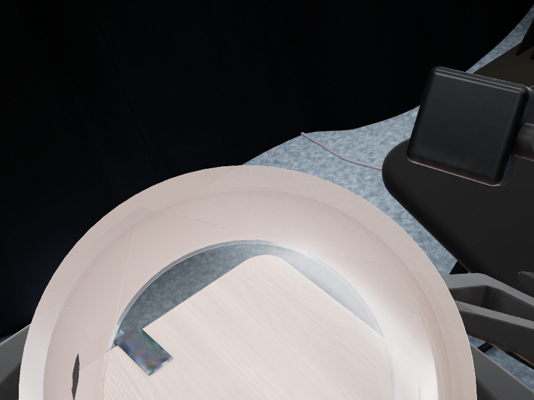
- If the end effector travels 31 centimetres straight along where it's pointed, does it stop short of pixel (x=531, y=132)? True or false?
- false
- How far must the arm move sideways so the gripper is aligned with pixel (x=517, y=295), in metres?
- 0.084 metres right
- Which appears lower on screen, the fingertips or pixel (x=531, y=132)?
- the fingertips
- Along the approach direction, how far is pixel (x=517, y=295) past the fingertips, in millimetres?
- 98 millimetres
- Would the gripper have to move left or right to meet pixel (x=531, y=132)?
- right
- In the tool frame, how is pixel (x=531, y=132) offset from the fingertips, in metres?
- 0.108 metres right / 0.040 metres down / 0.175 metres forward
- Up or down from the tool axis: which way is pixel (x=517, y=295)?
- down
